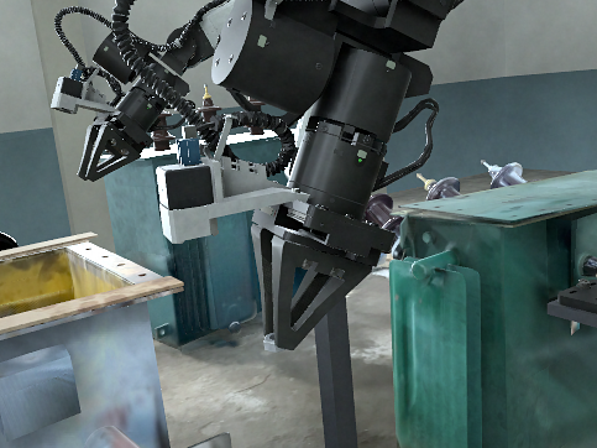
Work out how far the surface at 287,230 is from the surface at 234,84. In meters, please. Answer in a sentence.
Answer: The straight-line distance between the surface at 287,230 and the surface at 234,84 is 0.096 m.
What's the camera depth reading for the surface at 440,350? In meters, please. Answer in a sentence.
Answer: The distance between the camera and the surface at 440,350 comes out to 1.542 m.
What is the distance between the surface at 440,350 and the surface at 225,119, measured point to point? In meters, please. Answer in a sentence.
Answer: The distance of the surface at 440,350 from the surface at 225,119 is about 1.260 m.
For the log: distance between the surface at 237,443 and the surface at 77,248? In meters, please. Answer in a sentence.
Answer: The actual distance between the surface at 237,443 and the surface at 77,248 is close to 1.382 m.
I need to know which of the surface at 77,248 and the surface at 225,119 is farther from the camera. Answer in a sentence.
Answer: When the surface at 77,248 and the surface at 225,119 are compared by camera distance, the farther is the surface at 77,248.
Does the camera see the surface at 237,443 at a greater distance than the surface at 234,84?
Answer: yes
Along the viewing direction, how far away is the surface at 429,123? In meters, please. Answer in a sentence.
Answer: The camera sees the surface at 429,123 at a depth of 0.464 m.
